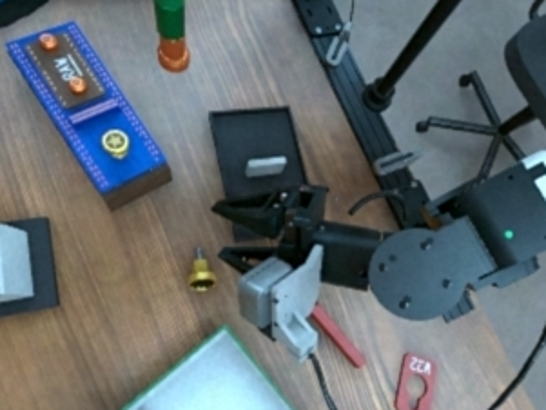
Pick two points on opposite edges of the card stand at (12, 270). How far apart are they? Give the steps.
Actual size: about 11.9 cm
Edge pixels: (7, 221), (17, 313)
Size in the image = sqrt((17 - 7)^2 + (313 - 221)^2) = 93 px
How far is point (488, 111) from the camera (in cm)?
156.9
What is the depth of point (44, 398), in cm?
45.0
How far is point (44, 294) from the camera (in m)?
0.464
